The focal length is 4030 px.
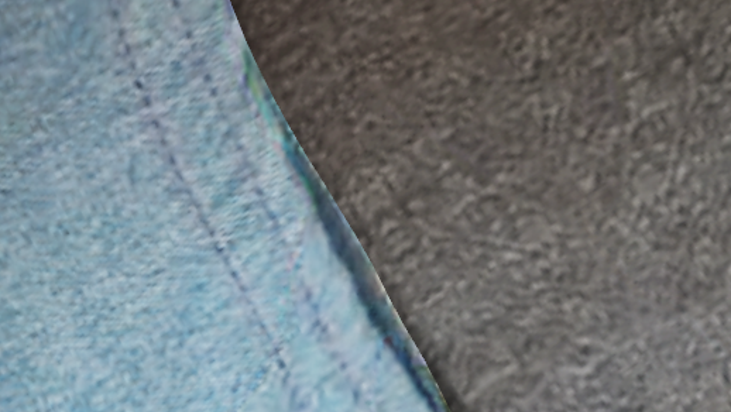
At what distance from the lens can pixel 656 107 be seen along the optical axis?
0.843 meters

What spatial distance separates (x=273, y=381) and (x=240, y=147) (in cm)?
5.1

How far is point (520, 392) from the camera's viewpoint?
2.735 feet

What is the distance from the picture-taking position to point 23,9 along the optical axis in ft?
2.790

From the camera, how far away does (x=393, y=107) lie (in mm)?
848

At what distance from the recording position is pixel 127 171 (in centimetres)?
84.5

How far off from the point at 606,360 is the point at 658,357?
0.035 feet

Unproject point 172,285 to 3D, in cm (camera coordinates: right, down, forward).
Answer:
(-4.0, 1.7, 83.9)

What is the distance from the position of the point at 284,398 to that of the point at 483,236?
5.4 centimetres

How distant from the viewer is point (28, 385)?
83.2cm

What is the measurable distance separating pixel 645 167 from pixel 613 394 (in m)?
0.048

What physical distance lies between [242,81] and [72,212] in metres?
0.045

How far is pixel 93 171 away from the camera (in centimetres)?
84.5

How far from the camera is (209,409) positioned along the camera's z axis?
831mm

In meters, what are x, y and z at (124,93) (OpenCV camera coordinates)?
(-0.051, -0.024, 0.849)

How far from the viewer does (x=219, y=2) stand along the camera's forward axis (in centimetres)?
85.4

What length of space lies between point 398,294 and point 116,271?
0.059 meters

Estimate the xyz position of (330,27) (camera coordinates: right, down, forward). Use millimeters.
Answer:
(-7, -38, 853)
